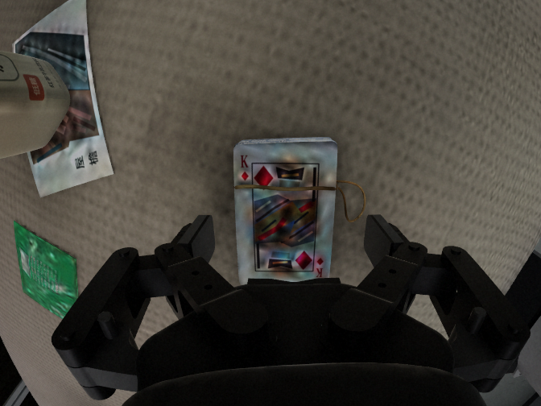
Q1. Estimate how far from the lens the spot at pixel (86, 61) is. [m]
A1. Somewhere near 0.138 meters.

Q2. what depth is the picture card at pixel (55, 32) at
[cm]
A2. I'd estimate 13.0 centimeters.

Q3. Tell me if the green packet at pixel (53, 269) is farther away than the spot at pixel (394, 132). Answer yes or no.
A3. yes

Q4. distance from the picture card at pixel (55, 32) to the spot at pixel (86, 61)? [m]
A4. roughly 0.047 meters

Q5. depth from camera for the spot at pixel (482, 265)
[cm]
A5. Somewhere near 17.7 centimeters.

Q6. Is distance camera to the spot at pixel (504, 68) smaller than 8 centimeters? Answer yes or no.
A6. no

